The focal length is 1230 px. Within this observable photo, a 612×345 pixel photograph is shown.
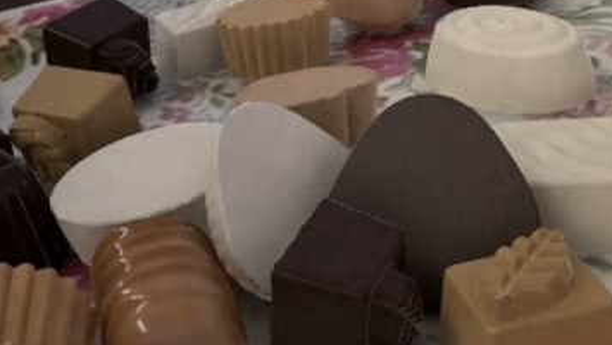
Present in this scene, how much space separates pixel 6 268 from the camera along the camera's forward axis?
180 mm

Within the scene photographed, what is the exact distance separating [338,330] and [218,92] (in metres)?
0.120

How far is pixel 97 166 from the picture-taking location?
22.4 cm

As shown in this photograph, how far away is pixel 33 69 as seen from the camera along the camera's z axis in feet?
1.013

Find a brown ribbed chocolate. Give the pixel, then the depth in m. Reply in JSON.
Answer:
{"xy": [176, 338], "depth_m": 0.176}

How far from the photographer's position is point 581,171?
0.205 m

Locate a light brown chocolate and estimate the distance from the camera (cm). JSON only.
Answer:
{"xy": [374, 2], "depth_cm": 29.2}

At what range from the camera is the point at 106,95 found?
0.782 feet

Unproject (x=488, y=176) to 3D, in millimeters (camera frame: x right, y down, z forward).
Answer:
(29, 1, 194)

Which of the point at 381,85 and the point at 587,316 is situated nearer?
the point at 587,316

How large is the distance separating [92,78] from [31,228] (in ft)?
0.135

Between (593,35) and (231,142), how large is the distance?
0.395 feet

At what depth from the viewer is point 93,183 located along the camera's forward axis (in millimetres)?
218

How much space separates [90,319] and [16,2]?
0.210 metres

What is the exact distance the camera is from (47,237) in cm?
21.8

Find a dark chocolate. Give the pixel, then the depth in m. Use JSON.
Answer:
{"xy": [319, 338], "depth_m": 0.176}

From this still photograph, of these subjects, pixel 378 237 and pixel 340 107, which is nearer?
pixel 378 237

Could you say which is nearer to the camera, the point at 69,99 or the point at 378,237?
the point at 378,237

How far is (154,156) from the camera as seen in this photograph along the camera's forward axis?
225 millimetres

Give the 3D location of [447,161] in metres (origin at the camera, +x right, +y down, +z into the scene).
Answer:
(0.022, -0.002, 0.196)
